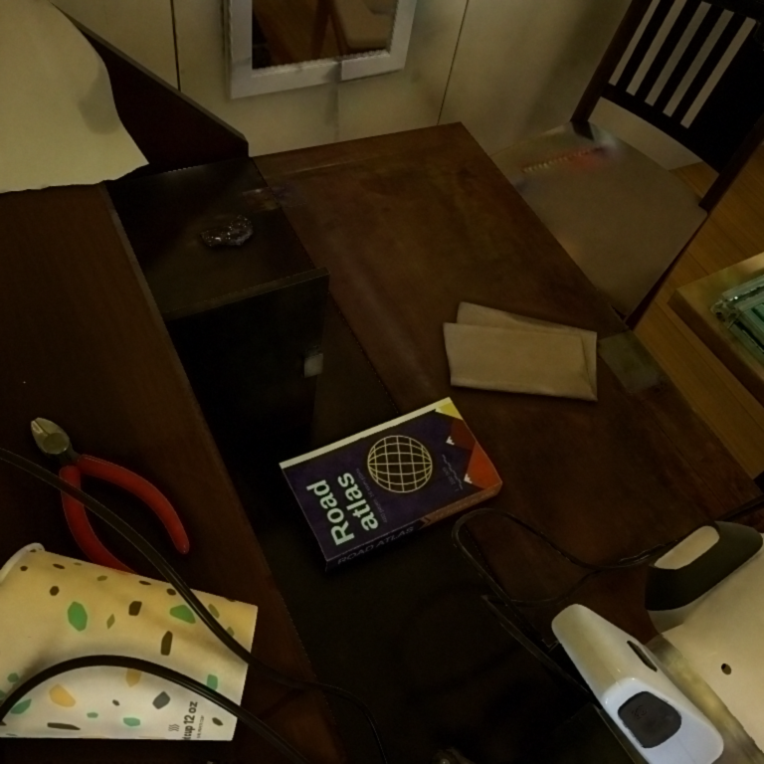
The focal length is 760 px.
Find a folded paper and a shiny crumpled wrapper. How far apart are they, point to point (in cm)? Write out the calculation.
Folded paper: pixel (483, 358), depth ≈ 85.7 cm
Shiny crumpled wrapper: pixel (240, 234), depth ≈ 90.7 cm
Gap in the image plane ≈ 32.4 cm
Depth gap = 90.7 − 85.7 = 5.0 cm
Distance = √(gap in the image plane² + depth gap²) = √(32.4² + 5.0²) = 32.8 cm
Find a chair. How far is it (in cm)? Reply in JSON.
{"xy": [631, 230], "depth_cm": 153.0}
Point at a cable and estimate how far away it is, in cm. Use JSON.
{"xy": [295, 681], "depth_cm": 37.2}
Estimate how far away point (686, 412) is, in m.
0.869
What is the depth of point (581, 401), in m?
0.851
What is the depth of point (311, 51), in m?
1.447
